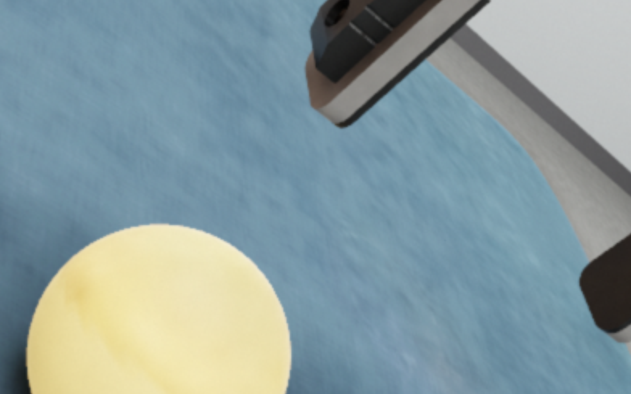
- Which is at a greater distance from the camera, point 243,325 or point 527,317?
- Point 527,317 is the farther one.
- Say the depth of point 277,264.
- Around 398 mm.
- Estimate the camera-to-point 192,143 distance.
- Close to 410 mm.
